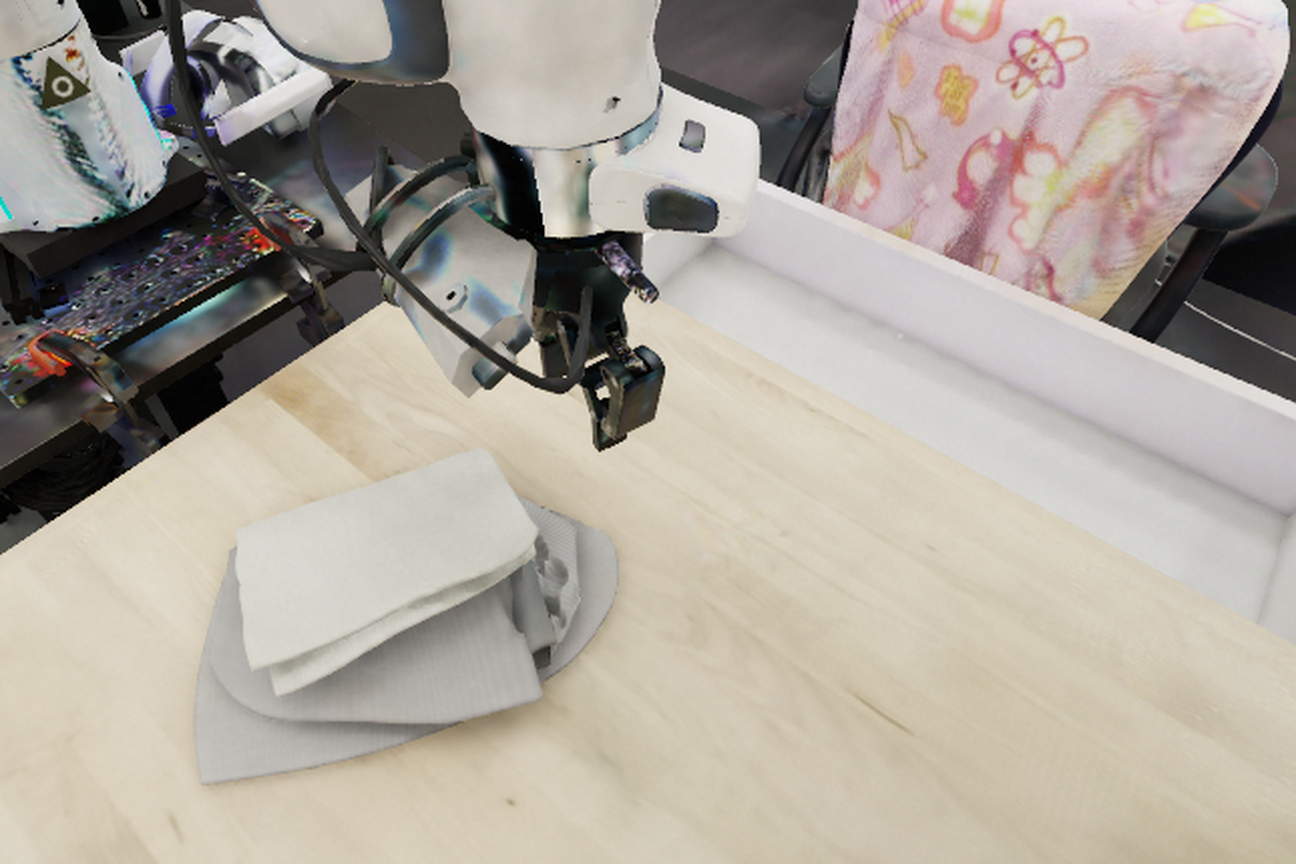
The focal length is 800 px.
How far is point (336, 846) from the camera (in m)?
0.456
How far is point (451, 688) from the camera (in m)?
0.485
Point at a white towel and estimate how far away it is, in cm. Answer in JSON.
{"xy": [461, 505], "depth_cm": 53.6}
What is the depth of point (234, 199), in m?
0.345
